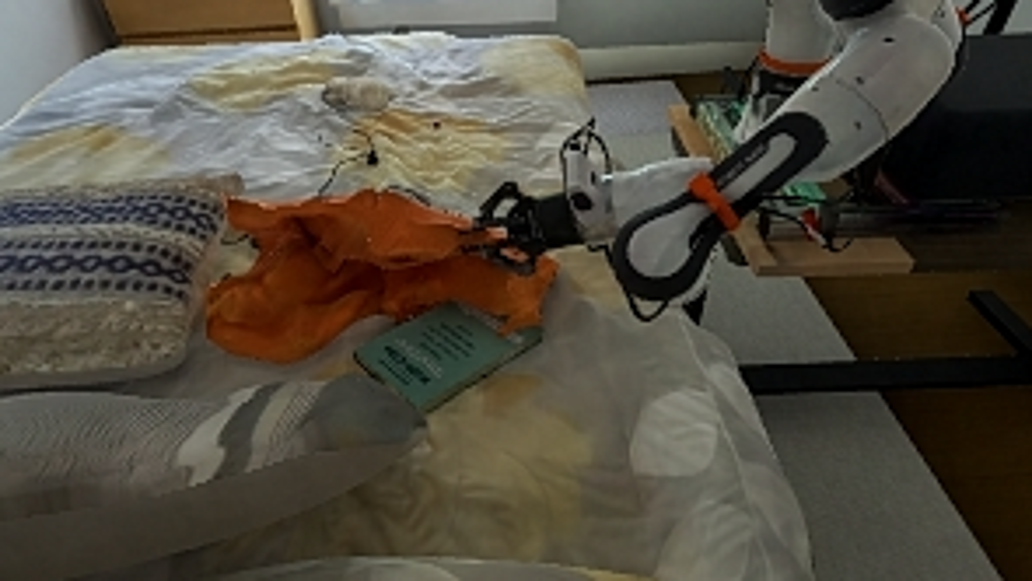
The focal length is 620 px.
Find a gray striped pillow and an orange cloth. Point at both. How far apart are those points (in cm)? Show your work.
Gray striped pillow: pixel (43, 509), depth ~ 48.3 cm
Orange cloth: pixel (295, 316), depth ~ 94.1 cm
Gap in the image plane ~ 14.9 cm
Depth gap = 94.1 - 48.3 = 45.8 cm
Distance = sqrt(gap in the image plane**2 + depth gap**2) = sqrt(14.9**2 + 45.8**2) = 48.2 cm
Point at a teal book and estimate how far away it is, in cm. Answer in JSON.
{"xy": [411, 365], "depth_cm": 87.1}
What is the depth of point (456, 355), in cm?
88.6
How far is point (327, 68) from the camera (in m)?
1.76
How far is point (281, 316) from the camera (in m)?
0.94
